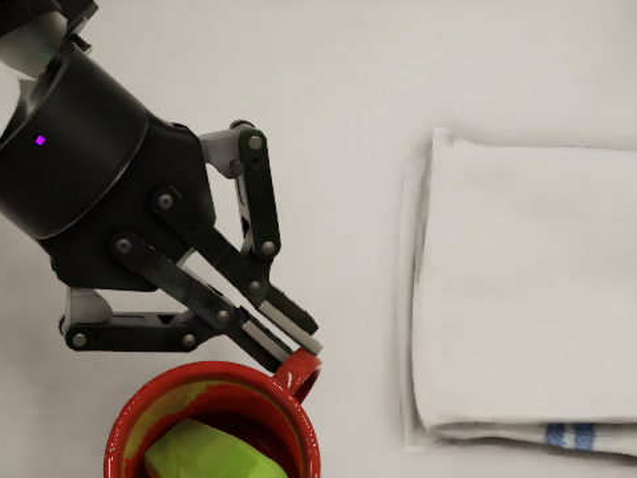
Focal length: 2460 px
### depth of the white folded cloth at (589, 244)
(Unit: mm)
1170 mm

### Estimate the distance between the camera and the spot at pixel (345, 189). (Unit: mm)
1205 mm

### Give the 3D distance separating the white folded cloth at (589, 244) and the spot at pixel (604, 318). (Unit: mm)
37 mm

### Check whether the distance from the camera to the spot at pixel (125, 32) exceeds 500 mm. Yes or no?
yes

### Find out if the spot at pixel (604, 318) is farther than 700 mm from the camera
Yes or no?
yes

